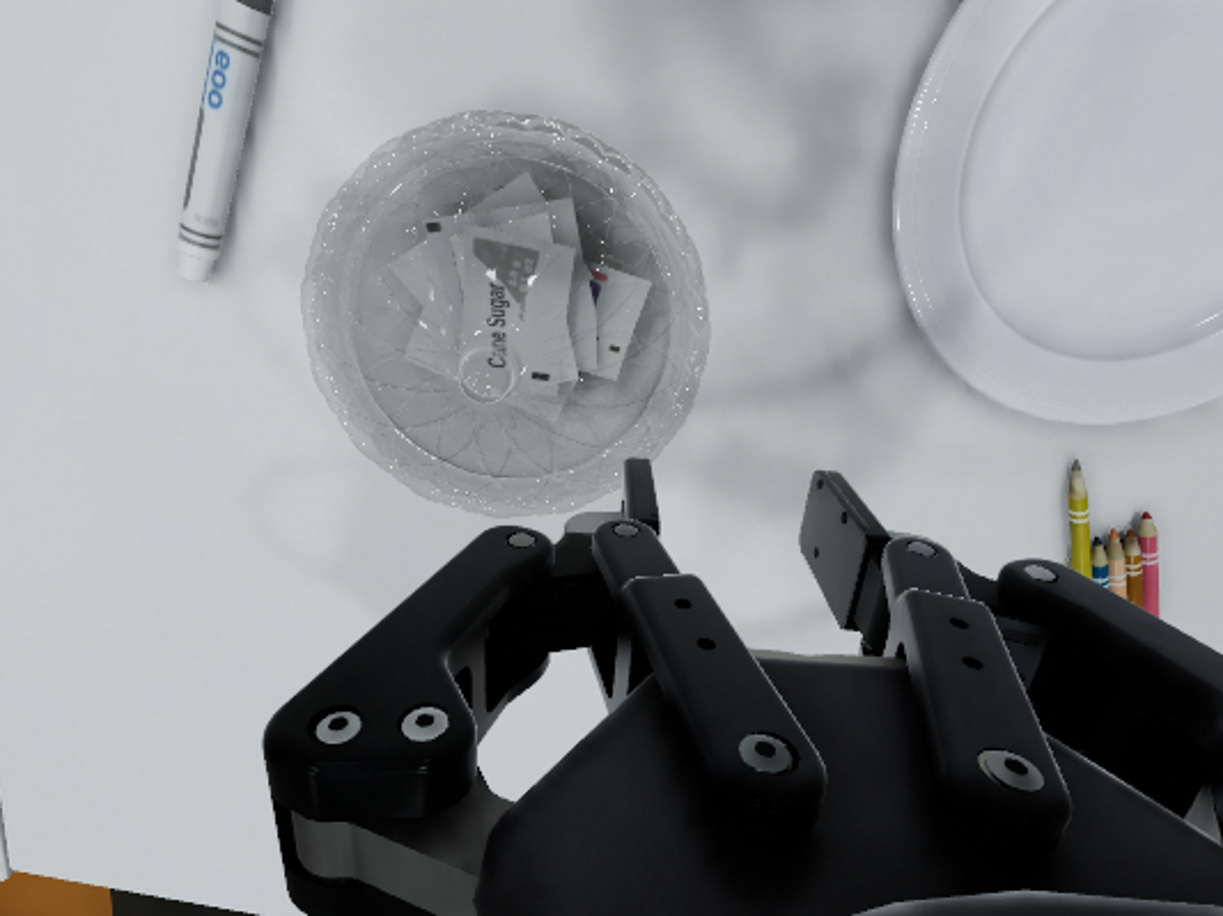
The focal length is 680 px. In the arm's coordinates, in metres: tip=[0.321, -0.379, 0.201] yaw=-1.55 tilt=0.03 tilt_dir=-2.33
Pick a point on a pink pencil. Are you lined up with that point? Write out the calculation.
Pink pencil: at (1150, 584)
Where the gripper would land: (677, 370)
Error right in the picture ≈ 0.220 m
Error up in the picture ≈ -0.084 m
Picture right, in the arm's axes = (cos(yaw), sin(yaw)) = (cos(-1.55), sin(-1.55)) = (0.021, -1.000)
Picture up, in the arm's axes = (-sin(yaw), cos(yaw)) = (1.000, 0.021)
Move = error right × picture right + error up × picture up = 0.220 × (0.021, -1.000) + (-0.084) × (1.000, 0.021) = (-0.079, -0.222) m
Goal = tip + move = (0.321, -0.379) + (-0.079, -0.222) = (0.242, -0.601) m
Length of the move = √((-0.079)² + (-0.222)²) = 0.236 m
Lined up (within 0.02 m)? 0.236 ≥ 0.02, so no
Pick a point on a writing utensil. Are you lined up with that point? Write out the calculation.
Writing utensil: at (1077, 531)
Where the gripper would land: (677, 370)
Error right in the picture ≈ 0.179 m
Error up in the picture ≈ -0.059 m
Picture right, in the arm's axes = (cos(yaw), sin(yaw)) = (cos(-1.55), sin(-1.55)) = (0.021, -1.000)
Picture up, in the arm's axes = (-sin(yaw), cos(yaw)) = (1.000, 0.021)
Move = error right × picture right + error up × picture up = 0.179 × (0.021, -1.000) + (-0.059) × (1.000, 0.021) = (-0.055, -0.180) m
Goal = tip + move = (0.321, -0.379) + (-0.055, -0.180) = (0.266, -0.559) m
Length of the move = √((-0.055)² + (-0.180)²) = 0.188 m
Lined up (within 0.02 m)? 0.188 ≥ 0.02, so no
